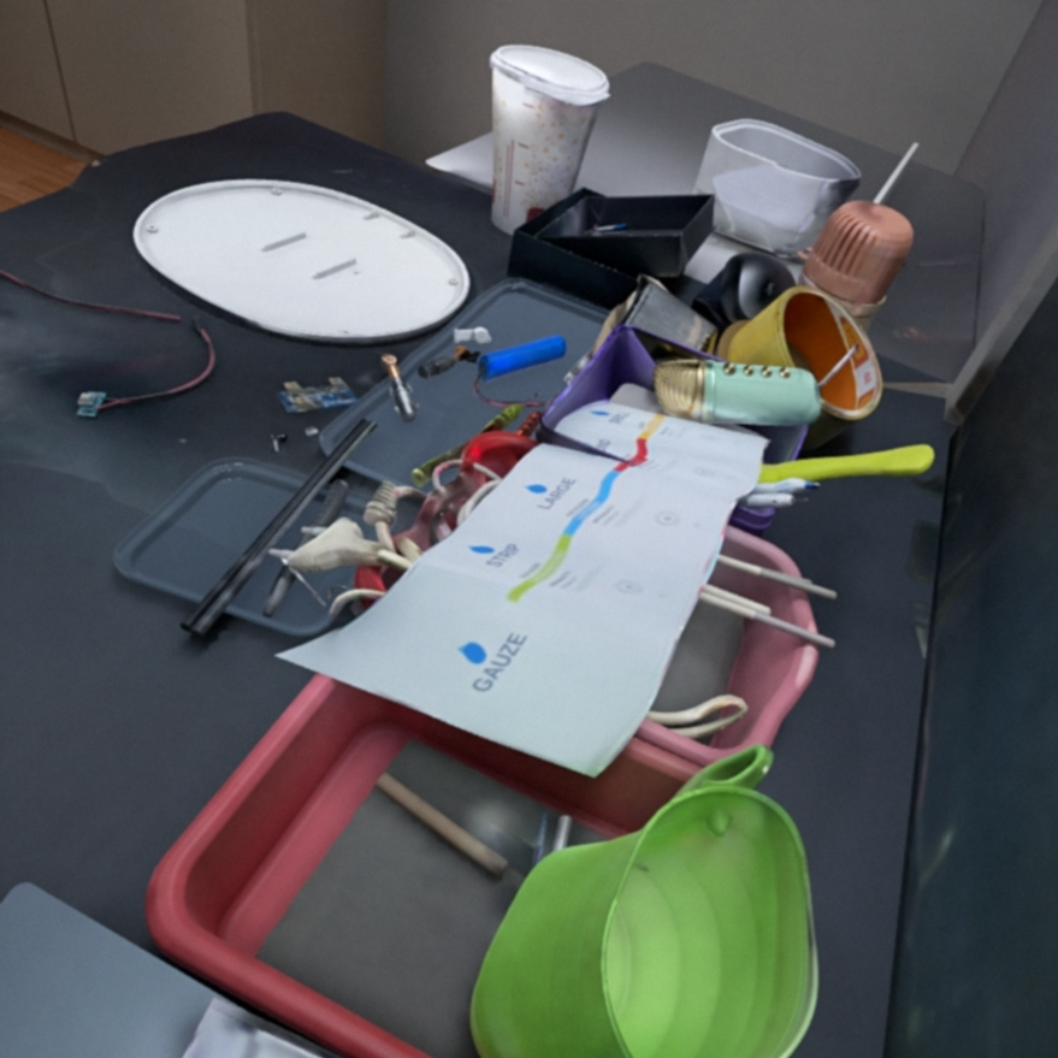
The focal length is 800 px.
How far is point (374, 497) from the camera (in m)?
0.333
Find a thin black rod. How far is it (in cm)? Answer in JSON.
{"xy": [307, 491], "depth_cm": 38.9}
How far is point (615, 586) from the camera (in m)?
0.308
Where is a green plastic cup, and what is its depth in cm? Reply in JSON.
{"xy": [628, 985], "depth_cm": 26.7}
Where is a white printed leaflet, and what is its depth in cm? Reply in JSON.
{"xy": [604, 590], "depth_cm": 30.4}
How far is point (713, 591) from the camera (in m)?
0.356
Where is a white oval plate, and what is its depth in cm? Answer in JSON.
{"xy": [374, 276], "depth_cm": 57.0}
